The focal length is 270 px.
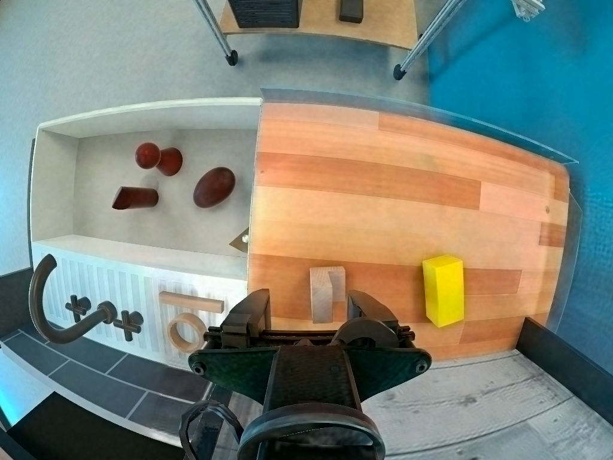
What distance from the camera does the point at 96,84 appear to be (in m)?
0.707

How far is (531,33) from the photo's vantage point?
275 millimetres

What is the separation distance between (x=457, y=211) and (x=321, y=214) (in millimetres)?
134

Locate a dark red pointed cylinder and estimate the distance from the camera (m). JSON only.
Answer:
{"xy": [146, 199], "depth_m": 0.288}

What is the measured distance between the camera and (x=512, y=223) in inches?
9.12

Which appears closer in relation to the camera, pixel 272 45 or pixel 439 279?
pixel 439 279

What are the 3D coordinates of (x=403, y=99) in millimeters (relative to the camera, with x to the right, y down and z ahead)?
(305, -413, 731)

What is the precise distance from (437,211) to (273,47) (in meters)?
0.778

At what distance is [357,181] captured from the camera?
0.745ft

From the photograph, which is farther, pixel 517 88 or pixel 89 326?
pixel 517 88

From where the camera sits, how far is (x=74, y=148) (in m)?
0.301

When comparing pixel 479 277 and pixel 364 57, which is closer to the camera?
pixel 479 277

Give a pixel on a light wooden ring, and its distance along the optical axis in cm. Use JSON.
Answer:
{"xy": [183, 318], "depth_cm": 22.5}

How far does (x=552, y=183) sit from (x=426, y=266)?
218mm

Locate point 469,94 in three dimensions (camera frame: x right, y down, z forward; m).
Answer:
(0.399, -0.330, 0.505)

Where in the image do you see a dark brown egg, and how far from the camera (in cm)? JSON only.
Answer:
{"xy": [213, 179], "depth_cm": 27.8}

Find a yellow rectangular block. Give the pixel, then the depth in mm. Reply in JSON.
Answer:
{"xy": [442, 281], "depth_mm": 207}

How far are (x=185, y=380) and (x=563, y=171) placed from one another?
51.8cm

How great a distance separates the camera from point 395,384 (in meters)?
0.095

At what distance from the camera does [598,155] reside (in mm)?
204

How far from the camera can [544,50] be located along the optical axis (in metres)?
0.260

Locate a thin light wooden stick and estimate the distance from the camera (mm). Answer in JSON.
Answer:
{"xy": [193, 301], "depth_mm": 228}
